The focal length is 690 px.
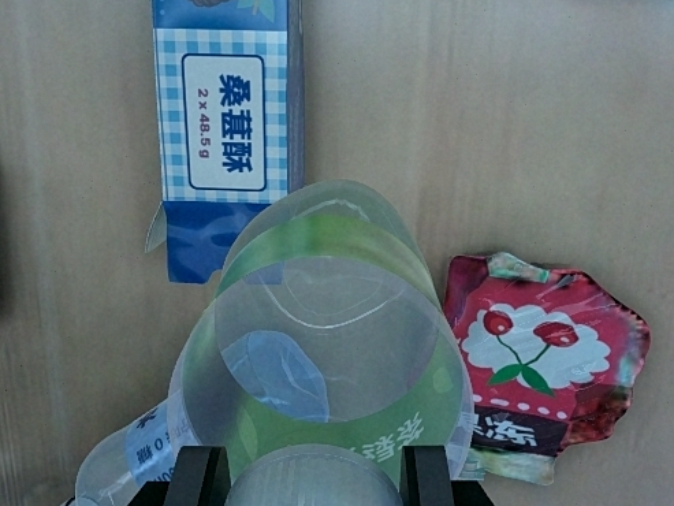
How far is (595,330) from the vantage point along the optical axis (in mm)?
322

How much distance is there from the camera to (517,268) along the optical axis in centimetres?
31.6

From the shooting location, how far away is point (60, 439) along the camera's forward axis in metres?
0.388

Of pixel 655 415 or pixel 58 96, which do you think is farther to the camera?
pixel 655 415

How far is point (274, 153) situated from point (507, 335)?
132mm

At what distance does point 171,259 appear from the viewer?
295mm

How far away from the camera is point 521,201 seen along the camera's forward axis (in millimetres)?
333

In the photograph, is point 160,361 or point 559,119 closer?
point 559,119

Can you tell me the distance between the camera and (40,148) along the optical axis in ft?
1.115

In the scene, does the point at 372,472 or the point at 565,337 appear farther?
the point at 565,337

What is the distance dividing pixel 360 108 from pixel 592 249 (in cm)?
13.3

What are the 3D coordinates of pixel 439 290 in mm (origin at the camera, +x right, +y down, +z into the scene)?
(52, 19, 349)

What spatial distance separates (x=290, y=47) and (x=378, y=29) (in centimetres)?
5.5

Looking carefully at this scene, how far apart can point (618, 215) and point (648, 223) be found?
15 millimetres

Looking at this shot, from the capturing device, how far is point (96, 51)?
1.065 ft

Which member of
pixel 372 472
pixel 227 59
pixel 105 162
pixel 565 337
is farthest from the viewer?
pixel 105 162

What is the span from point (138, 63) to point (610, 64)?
0.713 feet

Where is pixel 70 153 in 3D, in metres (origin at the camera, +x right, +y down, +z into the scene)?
(-0.130, -0.048, 0.340)

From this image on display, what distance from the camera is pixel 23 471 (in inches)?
15.58

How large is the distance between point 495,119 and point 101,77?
0.611ft

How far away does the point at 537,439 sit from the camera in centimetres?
34.9

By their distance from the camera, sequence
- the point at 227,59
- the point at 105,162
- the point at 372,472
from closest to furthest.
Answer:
the point at 372,472
the point at 227,59
the point at 105,162

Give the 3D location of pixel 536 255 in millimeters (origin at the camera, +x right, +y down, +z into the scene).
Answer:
(99, 1, 341)
